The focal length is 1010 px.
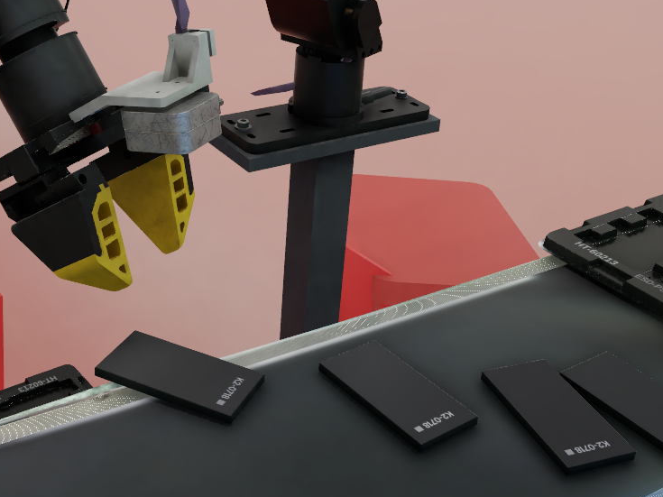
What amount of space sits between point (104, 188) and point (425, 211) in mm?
755

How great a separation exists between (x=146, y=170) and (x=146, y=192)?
0.59 inches

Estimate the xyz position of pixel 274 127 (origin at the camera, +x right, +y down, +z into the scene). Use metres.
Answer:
(-0.050, -0.106, 0.878)

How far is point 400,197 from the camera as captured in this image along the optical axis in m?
1.30

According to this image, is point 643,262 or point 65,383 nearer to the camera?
point 643,262

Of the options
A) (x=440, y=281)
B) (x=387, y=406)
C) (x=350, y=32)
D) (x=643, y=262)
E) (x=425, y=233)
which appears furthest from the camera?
(x=425, y=233)

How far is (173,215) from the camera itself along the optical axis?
2.019ft

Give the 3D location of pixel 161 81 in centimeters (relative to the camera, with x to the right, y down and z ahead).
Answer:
(-9.3, -9.2, 54.9)

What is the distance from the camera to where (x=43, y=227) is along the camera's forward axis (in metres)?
0.55

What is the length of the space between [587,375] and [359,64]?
375 millimetres

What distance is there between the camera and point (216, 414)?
0.56 m

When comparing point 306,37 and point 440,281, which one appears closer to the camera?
point 306,37

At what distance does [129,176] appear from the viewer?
0.62 m

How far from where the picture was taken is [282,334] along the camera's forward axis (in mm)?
1036

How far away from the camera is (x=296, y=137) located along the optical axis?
865mm

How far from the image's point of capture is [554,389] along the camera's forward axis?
0.60 metres

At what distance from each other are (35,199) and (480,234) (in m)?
0.75

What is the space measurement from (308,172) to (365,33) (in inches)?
5.87

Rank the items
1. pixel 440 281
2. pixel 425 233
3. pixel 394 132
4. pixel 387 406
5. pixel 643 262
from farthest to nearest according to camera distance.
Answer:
pixel 425 233 → pixel 440 281 → pixel 394 132 → pixel 643 262 → pixel 387 406

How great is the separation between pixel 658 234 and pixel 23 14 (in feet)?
1.65

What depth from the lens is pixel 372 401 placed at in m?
0.58

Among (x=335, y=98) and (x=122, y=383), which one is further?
(x=335, y=98)

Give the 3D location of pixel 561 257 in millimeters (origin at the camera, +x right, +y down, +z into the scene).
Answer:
(169, 6, 752)
